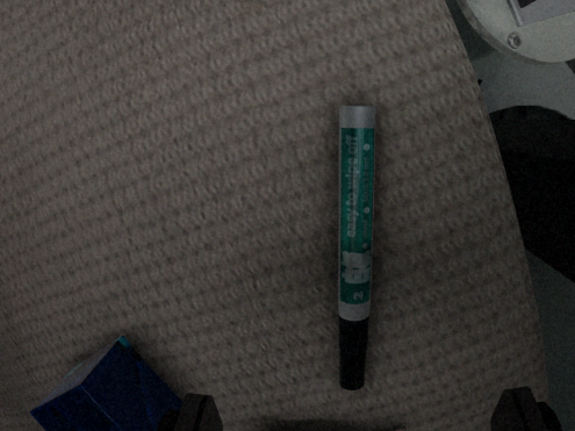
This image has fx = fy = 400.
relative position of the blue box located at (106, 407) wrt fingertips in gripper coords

left by 12.3 cm; down by 6.2 cm; forward by 2.5 cm

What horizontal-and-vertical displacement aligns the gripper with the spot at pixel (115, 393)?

left by 12.3 cm; down by 6.5 cm

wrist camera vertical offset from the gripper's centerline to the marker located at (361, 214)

up by 2.0 cm

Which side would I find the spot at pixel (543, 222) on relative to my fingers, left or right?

right

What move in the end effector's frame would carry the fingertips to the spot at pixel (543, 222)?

right by 23.0 cm; down by 10.3 cm; forward by 29.0 cm

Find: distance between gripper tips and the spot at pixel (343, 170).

10.0 cm

